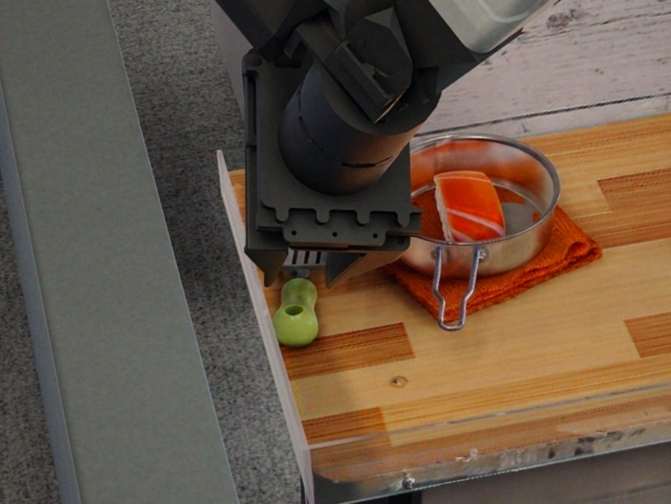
How far is the silver metal pan located at (521, 165) from point (369, 113)? A rough figure will do.
Answer:
29 centimetres
Straight-line distance, point (339, 402) to point (222, 244)? A rough figure will do.
Answer:
105 centimetres
Compute the depth of the silver metal pan located at (521, 165) in camera coordinates. A rough figure will do.
Answer:
143 centimetres
Check whether the distance from the camera to point (387, 1) exceeds 50 centimetres. Reply YES or NO.
Answer:
YES
Tell me the distance from the viewpoint to point (94, 182). A rough figure will do.
Answer:
112 centimetres
